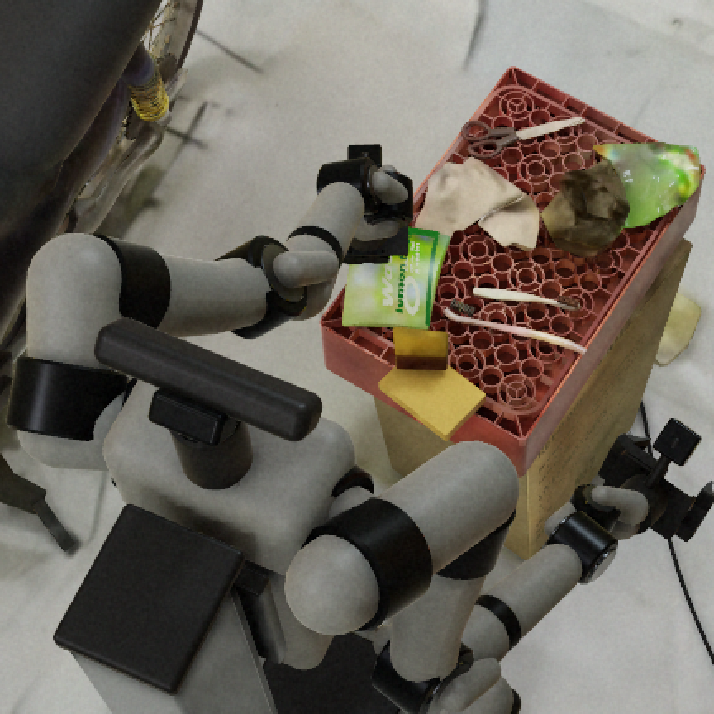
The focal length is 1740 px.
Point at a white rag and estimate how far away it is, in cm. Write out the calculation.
Location: (463, 190)
Endpoints: (428, 188), (538, 221)
Span in the image = √((538 - 428)² + (221 - 188)²) = 115 px
Real span ≈ 14.9 cm
Depth = focal length · real span / span in the image = 1740 · 14.9 / 115 = 225.4 cm
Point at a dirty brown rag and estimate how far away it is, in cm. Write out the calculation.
Location: (594, 215)
Endpoints: (549, 230), (625, 191)
Span in the image = √((625 - 549)² + (230 - 191)²) = 85 px
Real span ≈ 11.4 cm
Depth = focal length · real span / span in the image = 1740 · 11.4 / 85 = 233.4 cm
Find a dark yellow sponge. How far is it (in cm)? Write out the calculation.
Location: (417, 344)
Endpoints: (395, 348), (449, 348)
Span in the image = 449 - 395 = 54 px
Real span ≈ 6.6 cm
Depth = focal length · real span / span in the image = 1740 · 6.6 / 54 = 212.7 cm
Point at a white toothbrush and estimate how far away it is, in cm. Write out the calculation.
Location: (561, 299)
Endpoints: (474, 289), (579, 304)
Span in the image = √((579 - 474)² + (304 - 289)²) = 106 px
Real span ≈ 13.5 cm
Depth = focal length · real span / span in the image = 1740 · 13.5 / 106 = 221.6 cm
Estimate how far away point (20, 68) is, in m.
2.189
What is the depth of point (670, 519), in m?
2.038
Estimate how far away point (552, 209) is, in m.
2.215
